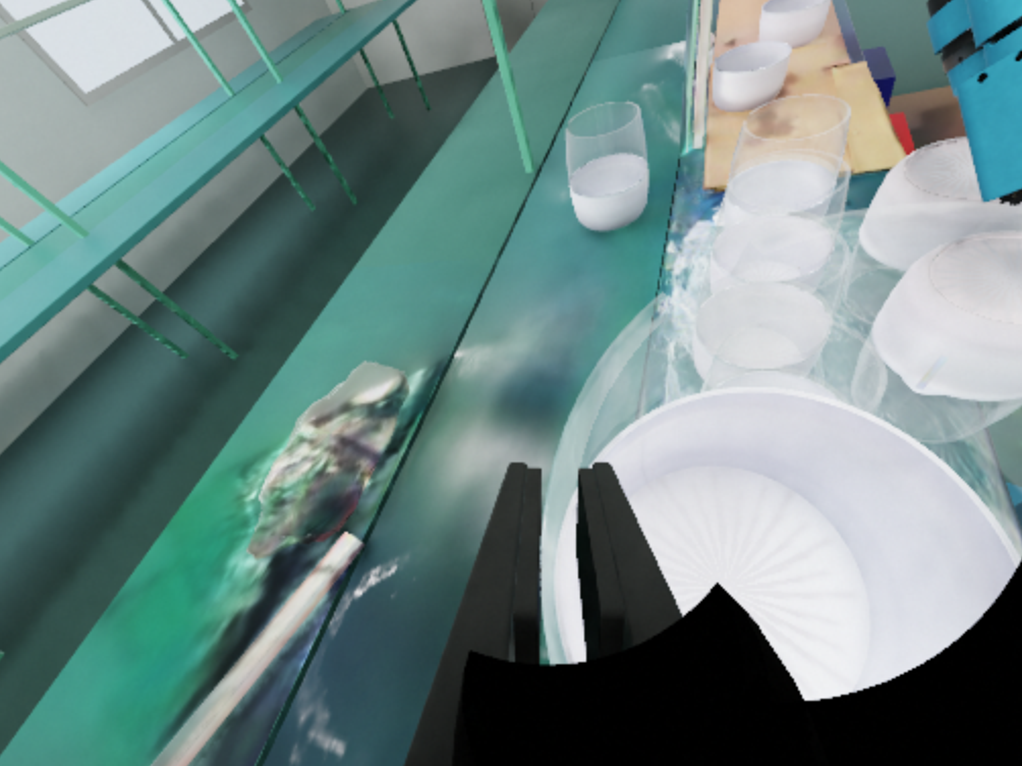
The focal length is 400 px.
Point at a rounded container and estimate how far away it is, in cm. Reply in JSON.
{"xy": [613, 135], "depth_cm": 71.9}
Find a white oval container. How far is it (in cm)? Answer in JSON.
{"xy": [754, 82], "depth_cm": 91.0}
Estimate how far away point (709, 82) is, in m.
1.093
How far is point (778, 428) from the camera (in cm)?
20.0
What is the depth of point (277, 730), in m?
0.490
